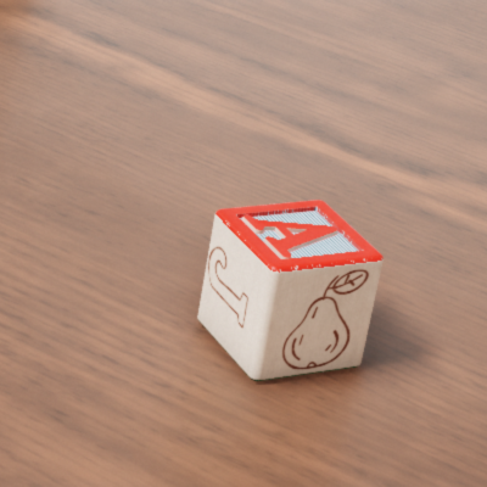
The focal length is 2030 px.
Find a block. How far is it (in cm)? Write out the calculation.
Location: (273, 313)
Edge pixels: (204, 276), (373, 305)
Apparent span = √((373 - 204)² + (305 - 276)²) = 171 px
Physical span ≈ 4.1 cm
Distance = focal length × physical span / apparent span = 2030 × 4.1 / 171 = 48.7 cm
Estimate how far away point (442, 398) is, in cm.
47.9
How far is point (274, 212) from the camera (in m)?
0.484
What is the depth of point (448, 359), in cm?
49.6
